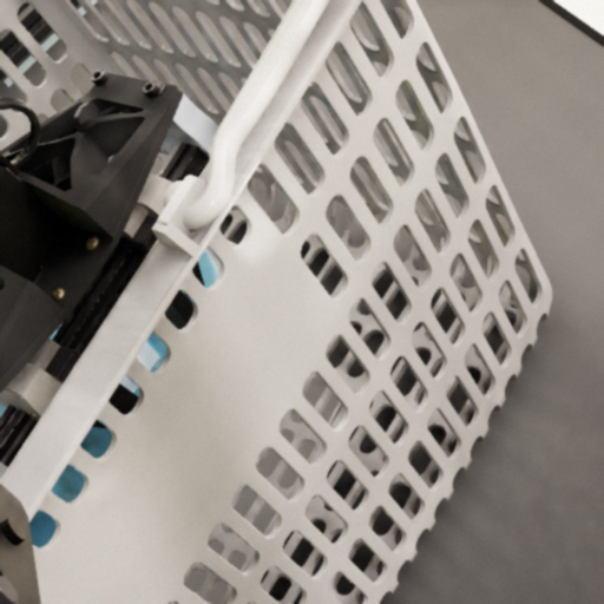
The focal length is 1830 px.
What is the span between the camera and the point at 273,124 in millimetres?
563

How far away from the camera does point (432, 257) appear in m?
0.679

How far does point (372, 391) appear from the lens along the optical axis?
67.5 centimetres

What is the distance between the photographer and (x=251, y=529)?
25.44 inches

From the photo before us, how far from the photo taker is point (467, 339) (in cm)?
71.7

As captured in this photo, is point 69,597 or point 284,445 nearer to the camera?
point 69,597

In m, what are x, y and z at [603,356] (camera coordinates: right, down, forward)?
(0.126, 0.023, 0.765)

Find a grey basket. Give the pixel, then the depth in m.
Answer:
[118, 520], 0.592 m

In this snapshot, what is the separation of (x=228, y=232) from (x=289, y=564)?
0.886ft

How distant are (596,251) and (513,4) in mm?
165

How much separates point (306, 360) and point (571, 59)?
289mm

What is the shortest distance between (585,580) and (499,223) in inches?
5.93

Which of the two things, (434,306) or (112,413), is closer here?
(112,413)

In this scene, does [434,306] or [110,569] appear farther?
[434,306]

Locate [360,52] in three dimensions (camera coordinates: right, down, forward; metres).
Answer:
(0.020, -0.083, 0.610)

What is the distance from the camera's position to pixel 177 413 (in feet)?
1.959

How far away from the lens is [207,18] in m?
1.020

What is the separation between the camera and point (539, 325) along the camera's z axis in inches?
31.11
